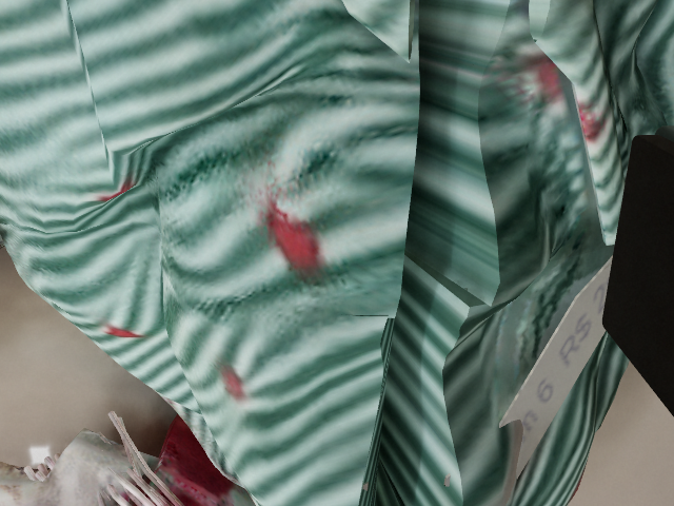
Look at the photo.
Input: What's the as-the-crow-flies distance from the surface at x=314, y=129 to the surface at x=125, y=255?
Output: about 6.3 centimetres
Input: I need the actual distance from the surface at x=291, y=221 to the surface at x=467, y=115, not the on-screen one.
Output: about 3.8 centimetres
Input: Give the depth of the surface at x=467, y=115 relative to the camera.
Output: about 12.9 centimetres
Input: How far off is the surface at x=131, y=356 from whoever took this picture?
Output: about 19.5 centimetres
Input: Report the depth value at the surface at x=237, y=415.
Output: about 15.1 centimetres
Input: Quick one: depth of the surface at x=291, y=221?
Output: about 13.3 centimetres
